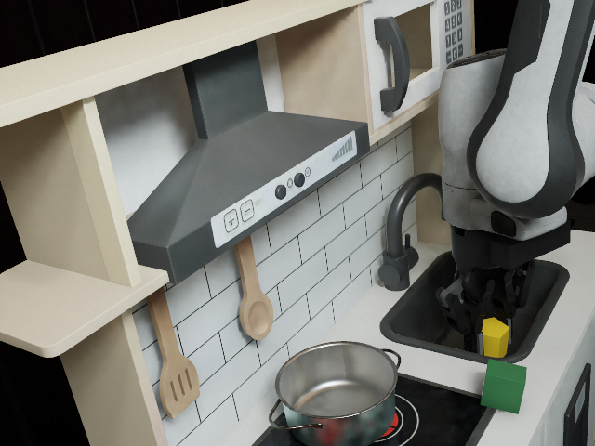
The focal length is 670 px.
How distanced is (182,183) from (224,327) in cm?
22.2

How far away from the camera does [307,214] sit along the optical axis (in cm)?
75.9

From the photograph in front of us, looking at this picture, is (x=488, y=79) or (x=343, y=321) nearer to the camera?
(x=488, y=79)

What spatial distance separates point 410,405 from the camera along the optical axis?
26.73 inches

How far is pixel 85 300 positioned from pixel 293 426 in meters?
0.270

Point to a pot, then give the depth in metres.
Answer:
(326, 410), 0.689 metres

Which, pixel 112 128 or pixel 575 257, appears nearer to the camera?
pixel 112 128

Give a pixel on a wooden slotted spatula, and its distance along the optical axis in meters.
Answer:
[178,367], 0.581 meters

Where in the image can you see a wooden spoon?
(252, 300)

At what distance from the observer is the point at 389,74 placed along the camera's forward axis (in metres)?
0.676

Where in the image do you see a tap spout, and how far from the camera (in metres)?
(401, 203), 0.860 metres

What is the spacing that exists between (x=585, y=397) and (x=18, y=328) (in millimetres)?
712

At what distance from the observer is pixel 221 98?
0.523 m

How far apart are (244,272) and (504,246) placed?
259 mm

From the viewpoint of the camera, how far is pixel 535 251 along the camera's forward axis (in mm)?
683

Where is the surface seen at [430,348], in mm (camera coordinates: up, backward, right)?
(-143, -764, 152)

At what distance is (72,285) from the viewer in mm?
444

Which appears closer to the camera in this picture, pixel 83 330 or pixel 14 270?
pixel 83 330

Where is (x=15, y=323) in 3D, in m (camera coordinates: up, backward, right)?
(-0.061, -0.407, -0.171)

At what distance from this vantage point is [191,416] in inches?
25.07

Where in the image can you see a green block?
(509, 395)

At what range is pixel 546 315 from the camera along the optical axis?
31.10 inches
